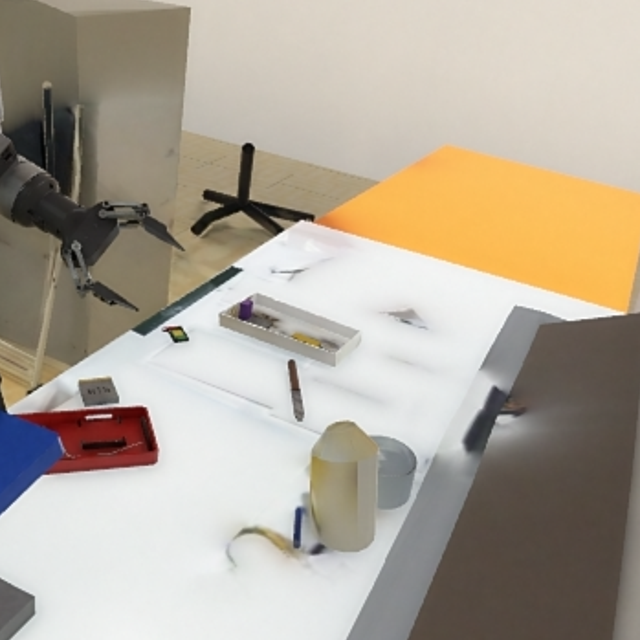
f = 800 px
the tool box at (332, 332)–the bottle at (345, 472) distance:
41 cm.
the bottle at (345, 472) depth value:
72 cm.
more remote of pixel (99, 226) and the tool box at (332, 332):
The tool box at (332, 332).
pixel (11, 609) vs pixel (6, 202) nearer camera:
Pixel (11, 609).
